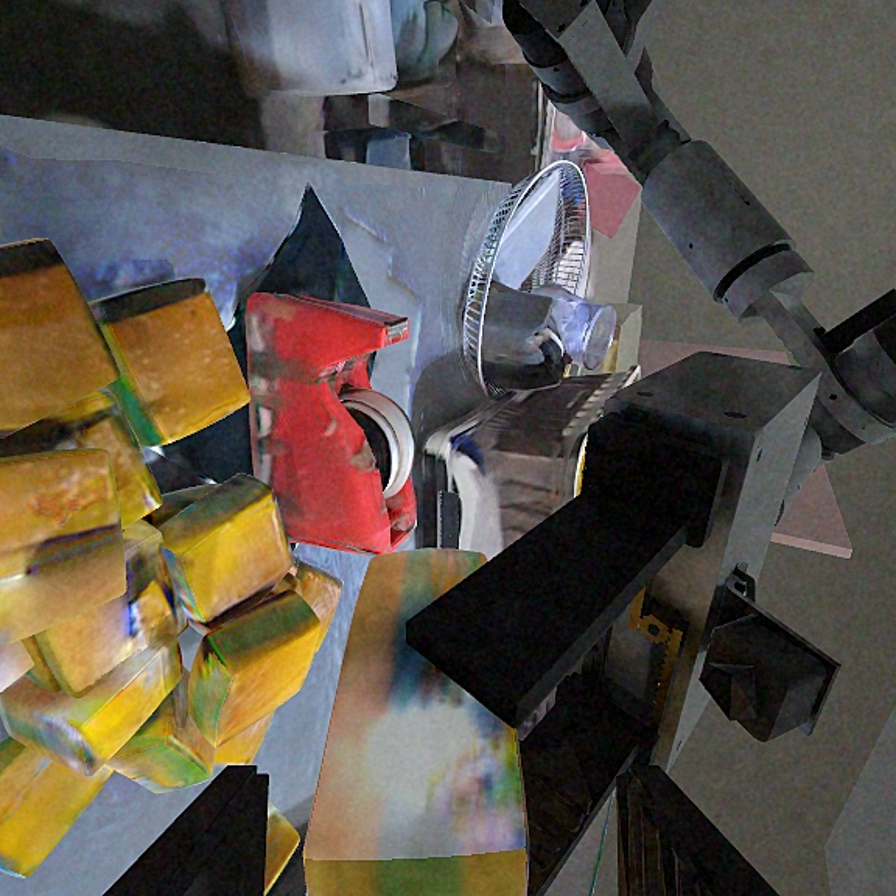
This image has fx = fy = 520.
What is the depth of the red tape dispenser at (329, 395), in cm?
40.1
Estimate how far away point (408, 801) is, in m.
0.080
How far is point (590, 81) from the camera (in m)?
0.326
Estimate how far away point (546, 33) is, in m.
0.312
